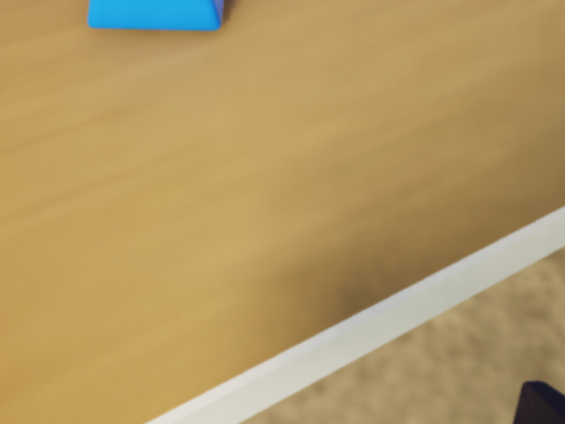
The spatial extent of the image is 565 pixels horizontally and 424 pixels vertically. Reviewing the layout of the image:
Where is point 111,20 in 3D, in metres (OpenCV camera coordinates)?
(-0.076, -0.085, 0.304)

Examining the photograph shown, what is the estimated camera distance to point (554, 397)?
10.0 centimetres

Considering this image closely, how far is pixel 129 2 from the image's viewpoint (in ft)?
0.980

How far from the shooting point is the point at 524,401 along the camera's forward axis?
0.107 m

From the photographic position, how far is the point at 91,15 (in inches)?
11.94

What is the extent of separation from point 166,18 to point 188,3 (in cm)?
1.2

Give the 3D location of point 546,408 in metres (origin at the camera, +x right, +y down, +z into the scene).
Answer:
(0.037, 0.028, 0.098)

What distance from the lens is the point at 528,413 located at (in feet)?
0.345

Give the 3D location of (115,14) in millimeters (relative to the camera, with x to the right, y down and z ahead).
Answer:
(-73, -87, 302)

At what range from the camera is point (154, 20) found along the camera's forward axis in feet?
0.997

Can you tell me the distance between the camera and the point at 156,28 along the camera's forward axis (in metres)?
0.306

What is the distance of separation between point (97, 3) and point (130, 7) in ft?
0.047

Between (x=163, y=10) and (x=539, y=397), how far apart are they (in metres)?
0.247

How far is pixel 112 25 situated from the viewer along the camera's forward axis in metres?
0.305

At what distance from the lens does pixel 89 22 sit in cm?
30.6
